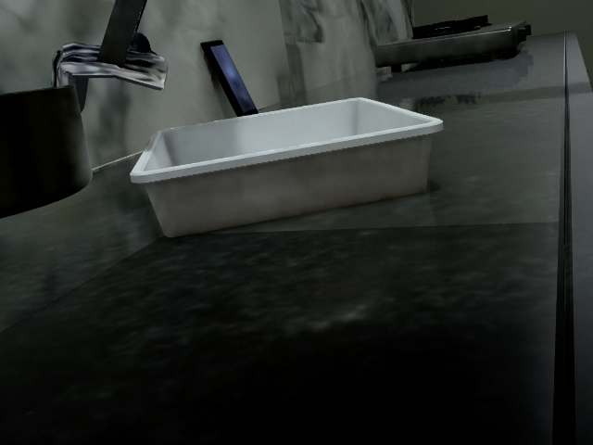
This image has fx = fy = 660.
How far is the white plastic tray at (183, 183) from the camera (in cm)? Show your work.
Physical size ≈ 21.9 cm
Opposite edges: (145, 187), (431, 136)
Size in pixels = √((431 - 145)² + (187 - 136)²) = 291 px
Distance = focal length · physical size / size in pixels = 660 · 21.9 / 291 = 49.7 cm
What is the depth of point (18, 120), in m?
0.241
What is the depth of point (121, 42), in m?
0.552
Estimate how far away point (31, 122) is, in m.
0.246
